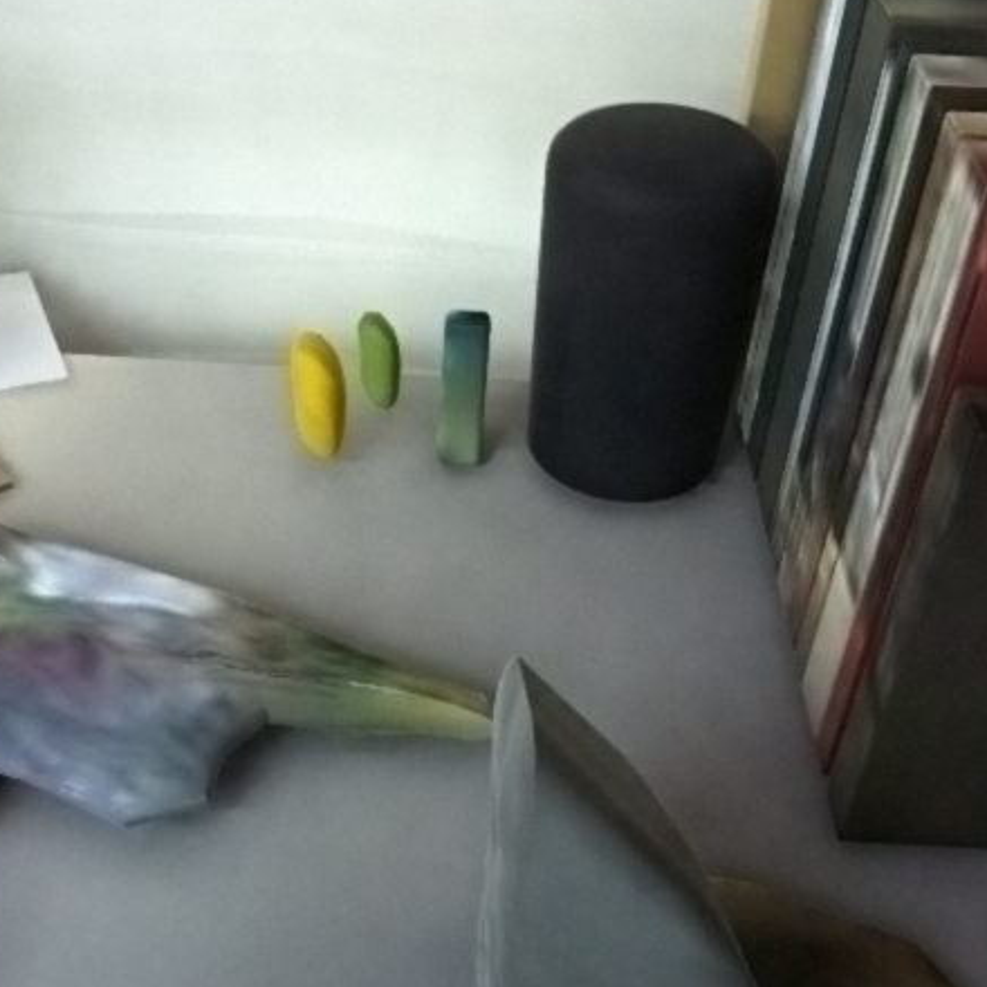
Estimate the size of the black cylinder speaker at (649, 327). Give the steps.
Physical size: about 18.8 cm
Edge pixels: (636, 502), (667, 103)
Size in pixels = sqrt((667 - 636)^2 + (502 - 103)^2) = 400 px
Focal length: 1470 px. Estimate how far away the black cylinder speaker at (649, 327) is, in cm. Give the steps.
Depth = focal length * physical size / size in pixels = 1470 * 18.8 / 400 = 69.1 cm
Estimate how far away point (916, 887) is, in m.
0.562
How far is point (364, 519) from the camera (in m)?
0.723
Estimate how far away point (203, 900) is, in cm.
54.9
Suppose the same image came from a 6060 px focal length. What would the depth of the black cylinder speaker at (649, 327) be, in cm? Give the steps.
Depth = focal length * physical size / size in pixels = 6060 * 18.8 / 400 = 284.8 cm
